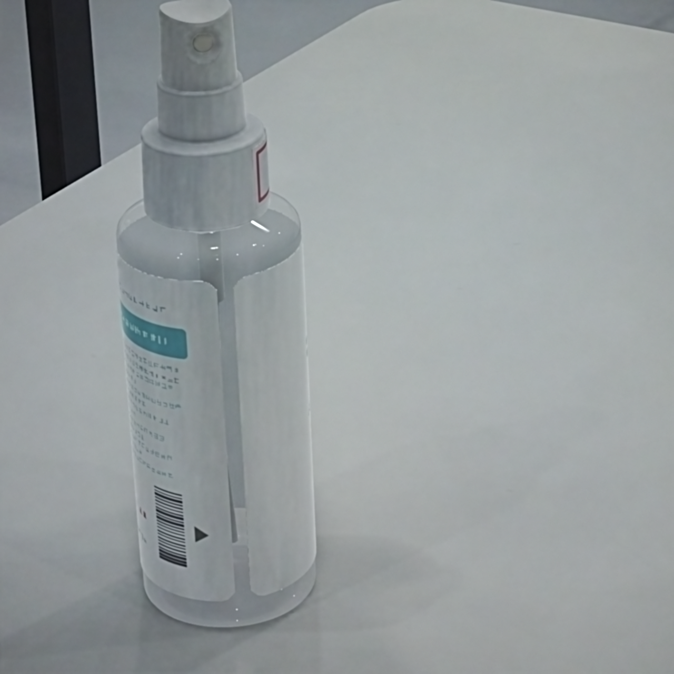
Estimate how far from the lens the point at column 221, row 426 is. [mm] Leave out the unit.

546

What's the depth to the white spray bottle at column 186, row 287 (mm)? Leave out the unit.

531

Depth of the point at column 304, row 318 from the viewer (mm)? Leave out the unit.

553

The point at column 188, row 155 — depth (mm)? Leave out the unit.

525

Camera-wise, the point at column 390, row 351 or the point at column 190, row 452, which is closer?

point at column 190, row 452

